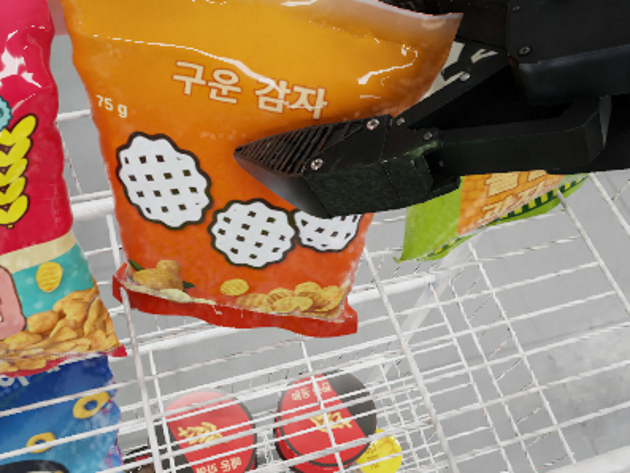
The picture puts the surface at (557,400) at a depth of 136.2 centimeters.
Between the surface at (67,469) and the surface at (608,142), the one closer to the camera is the surface at (608,142).
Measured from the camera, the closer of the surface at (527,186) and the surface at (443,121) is the surface at (443,121).
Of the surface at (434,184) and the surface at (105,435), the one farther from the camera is the surface at (105,435).
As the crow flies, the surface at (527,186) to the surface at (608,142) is 20.1 centimeters.
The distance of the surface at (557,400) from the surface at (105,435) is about 112.2 centimeters.
